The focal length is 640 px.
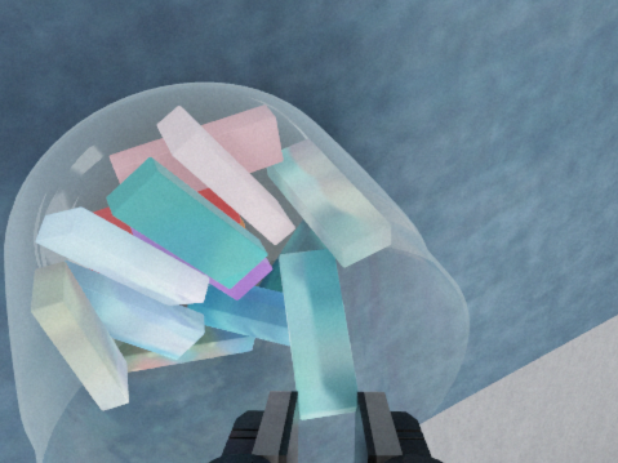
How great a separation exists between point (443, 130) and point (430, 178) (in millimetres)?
19

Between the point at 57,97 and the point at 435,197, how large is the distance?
5.08 inches

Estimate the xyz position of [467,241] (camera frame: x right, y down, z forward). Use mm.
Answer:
(63, 4, 251)

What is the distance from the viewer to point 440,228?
9.40 inches

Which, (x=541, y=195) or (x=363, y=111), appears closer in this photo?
(x=363, y=111)

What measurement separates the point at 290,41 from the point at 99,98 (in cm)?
4.9

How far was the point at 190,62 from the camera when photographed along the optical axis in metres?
0.159

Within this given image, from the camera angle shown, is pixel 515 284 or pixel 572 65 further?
pixel 515 284

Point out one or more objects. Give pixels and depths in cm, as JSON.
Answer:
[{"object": "muted teal block", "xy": [311, 301], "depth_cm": 16.2}]

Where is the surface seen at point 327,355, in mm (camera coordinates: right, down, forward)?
(5, 30, 156)

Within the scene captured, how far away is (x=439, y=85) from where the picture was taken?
19.6 cm

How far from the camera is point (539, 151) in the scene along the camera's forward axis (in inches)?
9.29

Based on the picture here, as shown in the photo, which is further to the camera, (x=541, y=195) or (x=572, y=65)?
(x=541, y=195)

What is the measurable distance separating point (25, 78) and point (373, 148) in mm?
99

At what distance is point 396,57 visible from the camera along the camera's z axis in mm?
183

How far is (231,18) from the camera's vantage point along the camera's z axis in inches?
6.17

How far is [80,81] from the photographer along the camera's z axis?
0.496 ft

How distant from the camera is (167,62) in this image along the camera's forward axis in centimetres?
15.7
